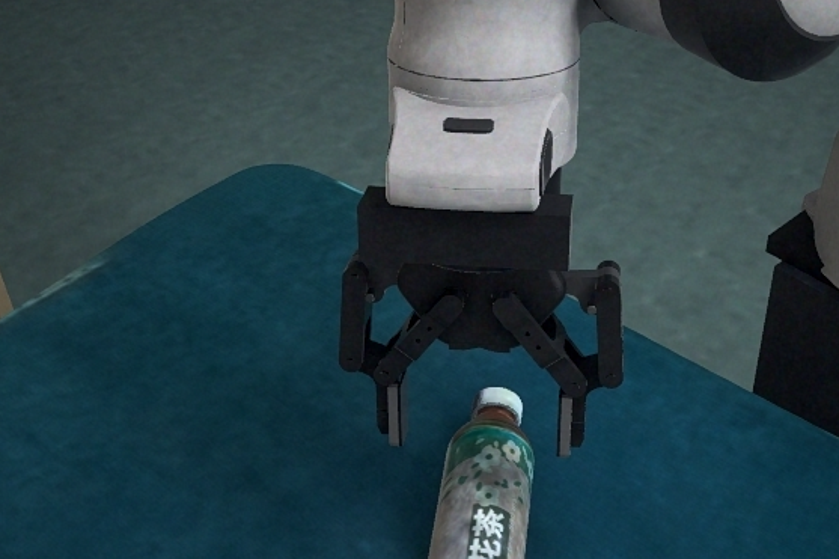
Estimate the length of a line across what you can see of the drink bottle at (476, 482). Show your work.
Actual span ≈ 5.2 cm
Opposite edges: (441, 479), (531, 489)
Span in pixels = √((531 - 441)² + (489 - 479)²) = 91 px
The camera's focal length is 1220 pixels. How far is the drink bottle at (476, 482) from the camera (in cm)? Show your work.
Depth = focal length · actual span / span in pixels = 1220 · 5.2 / 91 = 69.7 cm
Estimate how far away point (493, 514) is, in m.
0.669
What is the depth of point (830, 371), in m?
0.915
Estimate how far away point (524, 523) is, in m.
0.685
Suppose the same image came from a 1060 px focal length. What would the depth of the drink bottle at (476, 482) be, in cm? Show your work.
Depth = focal length · actual span / span in pixels = 1060 · 5.2 / 91 = 60.6 cm
